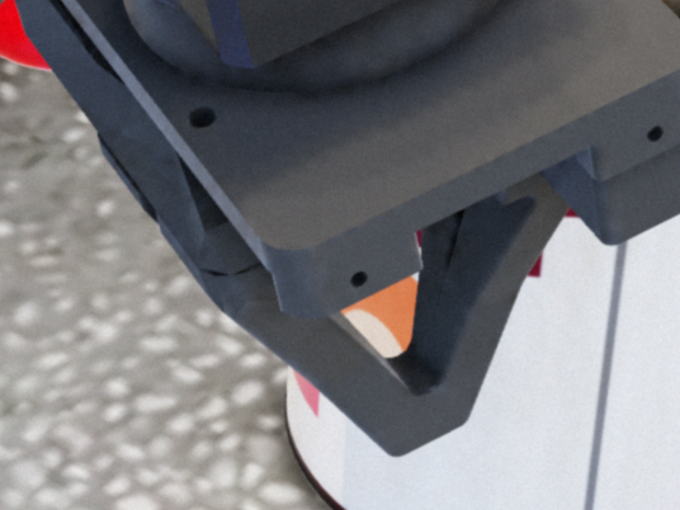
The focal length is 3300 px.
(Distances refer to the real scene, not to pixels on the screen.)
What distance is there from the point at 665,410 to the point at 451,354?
180 millimetres

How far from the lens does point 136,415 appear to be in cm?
74.8

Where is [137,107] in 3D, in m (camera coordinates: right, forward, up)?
(-0.029, 0.469, 0.021)

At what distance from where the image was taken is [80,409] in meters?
0.749

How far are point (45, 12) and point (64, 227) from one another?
31.4cm

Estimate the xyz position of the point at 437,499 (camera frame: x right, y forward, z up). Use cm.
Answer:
(2.1, 70.0, -5.2)

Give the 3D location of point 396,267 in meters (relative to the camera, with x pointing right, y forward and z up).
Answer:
(0.007, 0.429, -0.002)

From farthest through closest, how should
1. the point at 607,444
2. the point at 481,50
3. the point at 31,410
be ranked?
the point at 31,410 → the point at 607,444 → the point at 481,50

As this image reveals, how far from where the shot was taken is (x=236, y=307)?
0.462 m

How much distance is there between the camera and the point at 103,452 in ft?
2.423

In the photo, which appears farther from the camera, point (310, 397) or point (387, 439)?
point (310, 397)

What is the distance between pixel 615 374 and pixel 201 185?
9.16 inches

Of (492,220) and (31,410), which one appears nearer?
(492,220)

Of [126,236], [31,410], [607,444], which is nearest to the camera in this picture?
[607,444]

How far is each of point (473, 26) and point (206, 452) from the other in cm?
30.8

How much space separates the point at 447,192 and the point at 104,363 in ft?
1.128

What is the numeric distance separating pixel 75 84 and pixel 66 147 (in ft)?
1.100

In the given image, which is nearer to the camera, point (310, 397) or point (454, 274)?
point (454, 274)

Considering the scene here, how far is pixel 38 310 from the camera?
2.541 ft

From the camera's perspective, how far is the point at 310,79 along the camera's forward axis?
439mm

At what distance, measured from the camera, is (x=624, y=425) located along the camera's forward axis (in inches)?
26.91

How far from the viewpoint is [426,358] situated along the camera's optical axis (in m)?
0.521

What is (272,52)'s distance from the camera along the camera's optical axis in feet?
1.363
